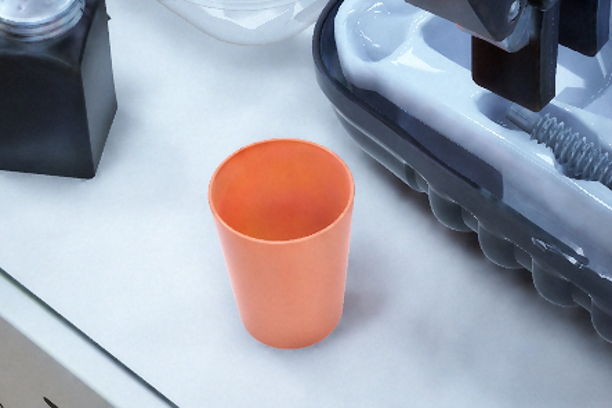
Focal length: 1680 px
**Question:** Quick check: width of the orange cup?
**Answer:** Approx. 3.7 centimeters.

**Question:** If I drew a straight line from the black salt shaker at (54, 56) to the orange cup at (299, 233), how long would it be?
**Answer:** Approx. 9.0 centimeters.

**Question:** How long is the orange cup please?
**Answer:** Approx. 6.1 centimeters.

